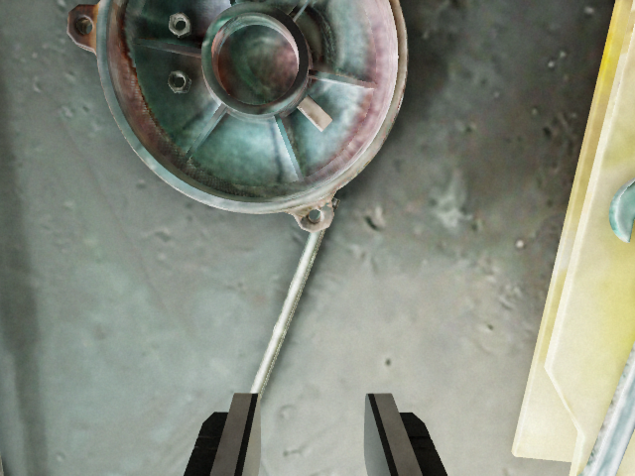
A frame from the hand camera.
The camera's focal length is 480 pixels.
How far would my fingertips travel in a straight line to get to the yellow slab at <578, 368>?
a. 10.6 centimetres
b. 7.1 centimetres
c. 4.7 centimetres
a
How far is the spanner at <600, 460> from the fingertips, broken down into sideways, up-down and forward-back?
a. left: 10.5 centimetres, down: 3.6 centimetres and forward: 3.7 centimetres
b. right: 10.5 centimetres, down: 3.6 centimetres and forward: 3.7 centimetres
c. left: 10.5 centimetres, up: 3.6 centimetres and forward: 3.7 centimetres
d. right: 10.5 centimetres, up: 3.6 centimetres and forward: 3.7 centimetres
b
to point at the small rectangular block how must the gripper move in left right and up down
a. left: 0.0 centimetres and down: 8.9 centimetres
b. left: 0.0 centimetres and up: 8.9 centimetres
b
